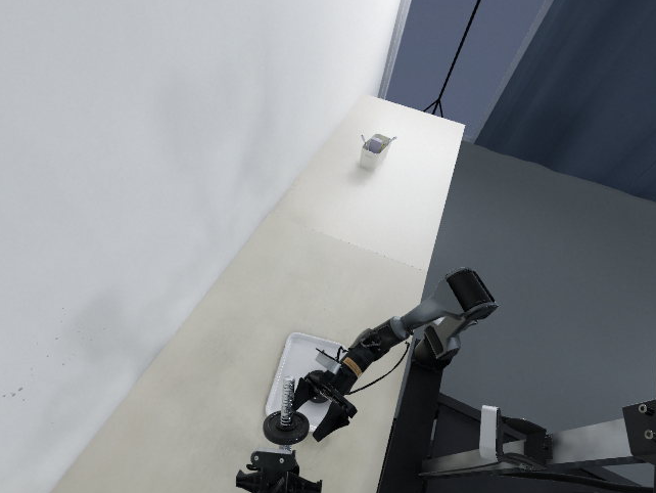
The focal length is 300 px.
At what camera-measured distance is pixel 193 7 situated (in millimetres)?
592

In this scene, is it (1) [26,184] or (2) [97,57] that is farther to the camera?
(2) [97,57]

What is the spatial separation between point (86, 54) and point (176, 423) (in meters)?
0.817

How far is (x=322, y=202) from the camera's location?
1400 millimetres

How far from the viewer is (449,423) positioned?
0.848 meters

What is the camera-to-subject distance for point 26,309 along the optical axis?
1.572 feet

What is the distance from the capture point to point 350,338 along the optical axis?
98.9cm

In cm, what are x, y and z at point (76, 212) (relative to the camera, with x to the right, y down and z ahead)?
(-42.5, -5.6, 50.5)

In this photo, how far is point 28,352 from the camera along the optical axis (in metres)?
0.505

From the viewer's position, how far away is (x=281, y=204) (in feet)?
4.455

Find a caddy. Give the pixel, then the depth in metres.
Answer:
(374, 163), 1.566 metres

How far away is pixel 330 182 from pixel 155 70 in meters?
0.994

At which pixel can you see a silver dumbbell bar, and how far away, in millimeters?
(284, 418), 587 millimeters

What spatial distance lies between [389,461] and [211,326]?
64.2 centimetres

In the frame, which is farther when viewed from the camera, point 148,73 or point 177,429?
point 177,429

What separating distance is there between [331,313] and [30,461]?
2.593 feet

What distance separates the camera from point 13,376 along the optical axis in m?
0.496

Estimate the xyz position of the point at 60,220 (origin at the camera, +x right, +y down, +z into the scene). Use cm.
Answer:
(-43.4, -4.0, 48.6)

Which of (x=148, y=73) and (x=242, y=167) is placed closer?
(x=148, y=73)
